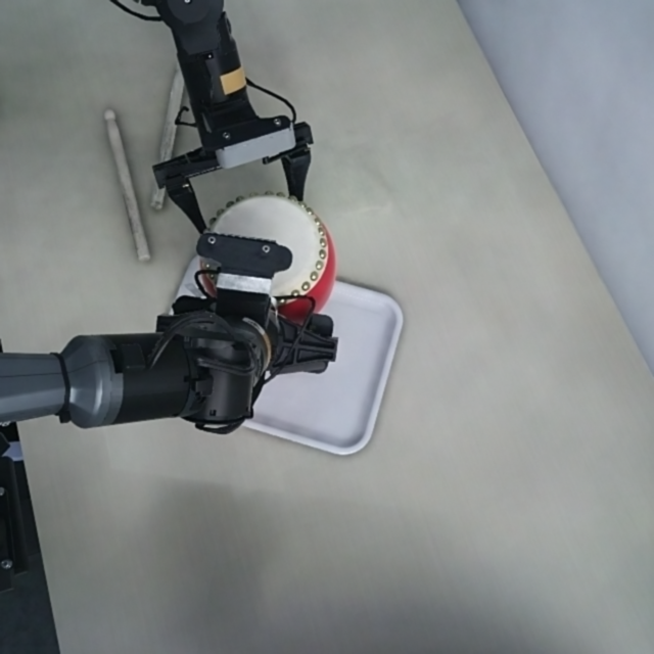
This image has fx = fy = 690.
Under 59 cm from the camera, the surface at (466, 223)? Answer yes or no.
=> No
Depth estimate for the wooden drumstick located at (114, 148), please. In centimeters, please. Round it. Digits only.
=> 88
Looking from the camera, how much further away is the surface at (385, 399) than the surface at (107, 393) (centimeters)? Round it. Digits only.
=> 37
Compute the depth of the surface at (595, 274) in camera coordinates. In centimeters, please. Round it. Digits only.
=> 84
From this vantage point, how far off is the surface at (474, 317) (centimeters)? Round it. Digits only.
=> 81
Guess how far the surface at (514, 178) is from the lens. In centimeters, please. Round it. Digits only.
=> 89
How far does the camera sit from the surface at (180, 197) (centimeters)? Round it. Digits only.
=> 68
